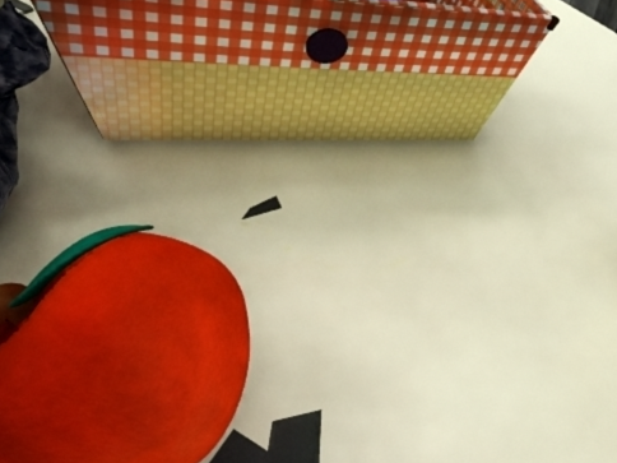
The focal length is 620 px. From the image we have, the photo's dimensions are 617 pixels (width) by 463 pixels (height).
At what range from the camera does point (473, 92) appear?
14.25 inches

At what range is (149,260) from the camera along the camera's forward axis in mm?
189

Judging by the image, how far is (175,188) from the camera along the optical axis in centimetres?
33.2

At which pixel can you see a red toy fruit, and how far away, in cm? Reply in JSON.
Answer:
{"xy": [79, 380], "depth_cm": 17.4}

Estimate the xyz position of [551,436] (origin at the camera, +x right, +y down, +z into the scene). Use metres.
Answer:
(0.097, 0.081, 0.242)

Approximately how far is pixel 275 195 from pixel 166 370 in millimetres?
167

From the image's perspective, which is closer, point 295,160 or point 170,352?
point 170,352

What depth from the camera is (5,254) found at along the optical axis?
0.290 metres

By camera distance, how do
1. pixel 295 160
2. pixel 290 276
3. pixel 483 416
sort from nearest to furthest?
1. pixel 483 416
2. pixel 290 276
3. pixel 295 160

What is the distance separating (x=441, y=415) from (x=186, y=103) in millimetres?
204

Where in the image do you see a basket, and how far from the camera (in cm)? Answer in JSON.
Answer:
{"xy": [152, 1], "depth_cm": 28.7}

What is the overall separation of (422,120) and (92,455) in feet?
0.867

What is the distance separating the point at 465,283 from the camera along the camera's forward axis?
0.985ft

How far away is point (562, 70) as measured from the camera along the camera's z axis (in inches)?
19.93

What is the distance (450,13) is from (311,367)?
0.190m

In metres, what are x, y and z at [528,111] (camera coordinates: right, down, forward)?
(0.166, -0.090, 0.441)

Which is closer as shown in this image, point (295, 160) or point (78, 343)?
point (78, 343)

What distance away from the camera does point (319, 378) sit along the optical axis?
0.255 meters

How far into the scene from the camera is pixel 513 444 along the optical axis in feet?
0.783
